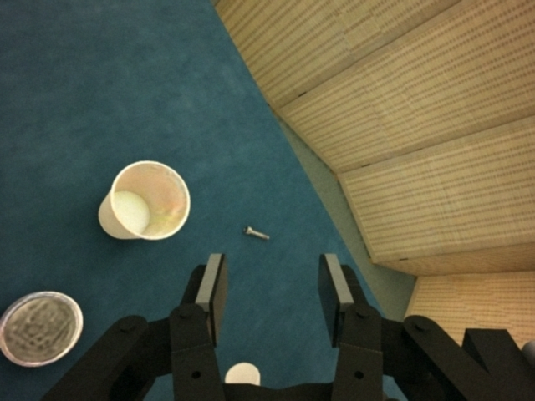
point (184, 32) depth - 48.8 cm
sideways and up-down end effector shift to the small white jar at pixel (35, 340) - 19.7 cm to the left, 12.5 cm down
point (72, 286) relative offset (hand frame) - 19.7 cm to the left, 11.5 cm down, 14.5 cm forward
Camera frame vertical offset sign from the tool axis for point (184, 32) - up
